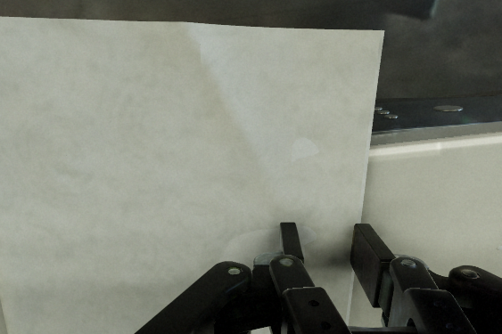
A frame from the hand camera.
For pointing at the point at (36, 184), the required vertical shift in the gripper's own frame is up.
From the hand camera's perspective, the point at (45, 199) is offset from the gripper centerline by 0.02 meters up.
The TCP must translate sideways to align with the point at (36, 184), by 0.14 meters to the left.
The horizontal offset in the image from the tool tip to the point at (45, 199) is 0.13 meters to the left.
